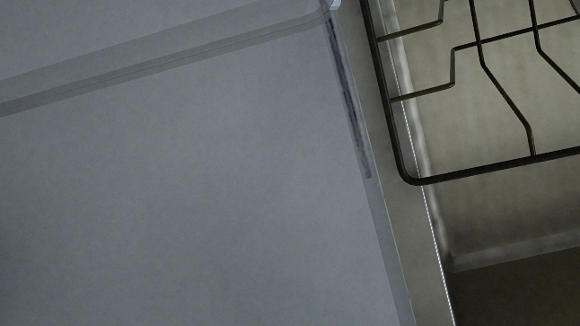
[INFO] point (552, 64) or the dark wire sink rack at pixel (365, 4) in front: the dark wire sink rack at pixel (365, 4)
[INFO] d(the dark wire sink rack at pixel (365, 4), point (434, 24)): 3.0 cm
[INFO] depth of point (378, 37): 29.3 cm
